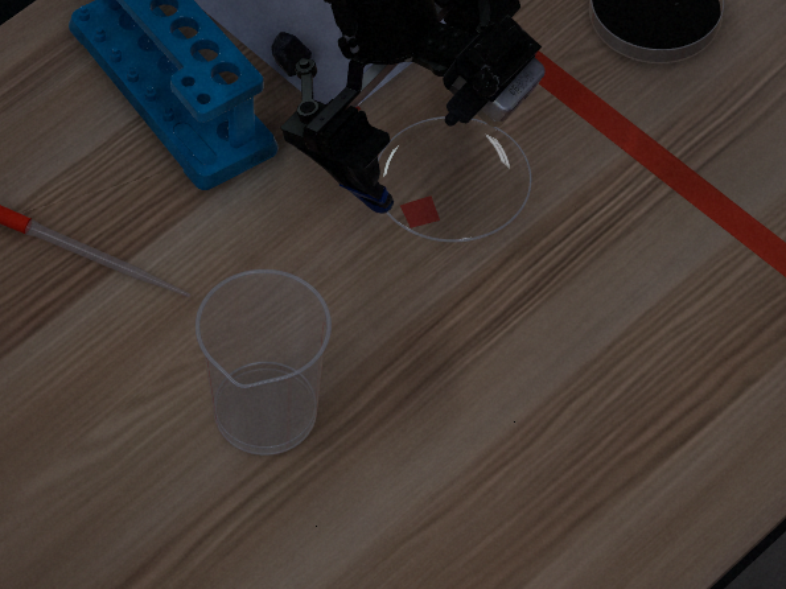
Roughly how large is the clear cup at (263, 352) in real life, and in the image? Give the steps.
Actual span ≈ 11.3 cm
Edges: (263, 269), (263, 455)
Span in pixels = 455 - 269 = 186 px
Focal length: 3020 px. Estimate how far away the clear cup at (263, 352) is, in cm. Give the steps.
Distance = focal length × actual span / span in pixels = 3020 × 11.3 / 186 = 183.5 cm
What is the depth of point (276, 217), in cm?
187.9
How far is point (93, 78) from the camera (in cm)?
194.1
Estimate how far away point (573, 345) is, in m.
1.83
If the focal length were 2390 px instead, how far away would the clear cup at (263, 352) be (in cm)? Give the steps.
Distance = focal length × actual span / span in pixels = 2390 × 11.3 / 186 = 145.2 cm
